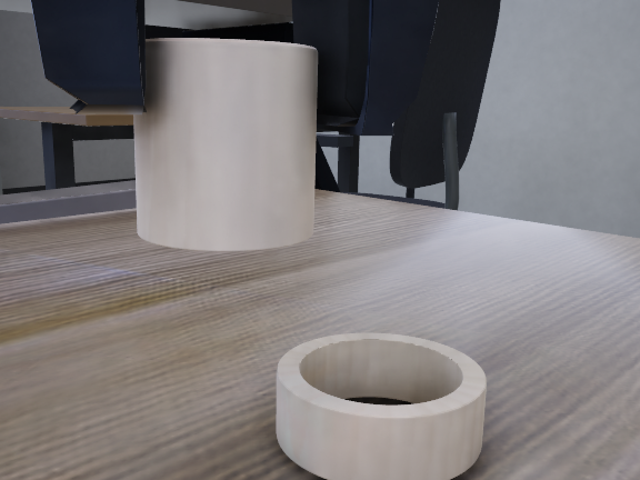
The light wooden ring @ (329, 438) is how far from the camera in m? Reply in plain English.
I'd estimate 0.118 metres.
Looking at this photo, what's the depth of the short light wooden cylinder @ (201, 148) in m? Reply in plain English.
It's about 0.095 metres away.
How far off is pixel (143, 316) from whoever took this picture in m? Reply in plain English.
0.208 metres or so.
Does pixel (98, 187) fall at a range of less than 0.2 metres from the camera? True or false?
false
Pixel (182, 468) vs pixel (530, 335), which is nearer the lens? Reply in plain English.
It looks like pixel (182, 468) is nearer.
